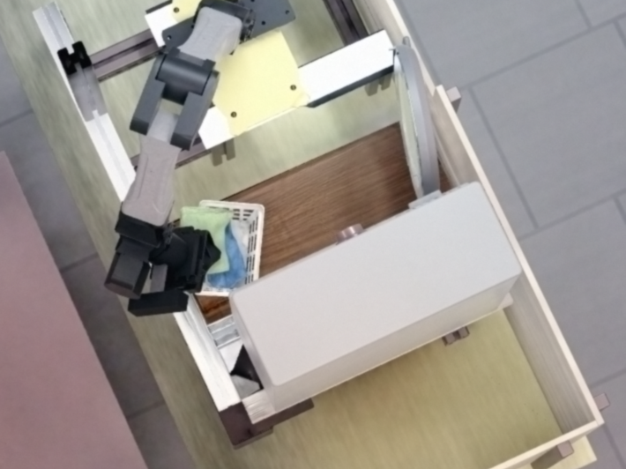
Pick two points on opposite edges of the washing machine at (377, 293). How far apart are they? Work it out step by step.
Physical span ≈ 38.9 cm
Endpoints: (247, 354), (506, 234)
Apparent span = sqrt((506 - 247)^2 + (354 - 234)^2) = 285 px
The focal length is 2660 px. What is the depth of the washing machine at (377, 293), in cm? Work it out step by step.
Depth = focal length * physical span / apparent span = 2660 * 38.9 / 285 = 363.1 cm
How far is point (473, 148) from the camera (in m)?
5.023
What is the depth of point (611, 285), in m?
4.972
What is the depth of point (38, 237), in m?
4.283
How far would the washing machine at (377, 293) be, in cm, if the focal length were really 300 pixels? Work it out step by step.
Depth = focal length * physical span / apparent span = 300 * 38.9 / 285 = 40.9 cm
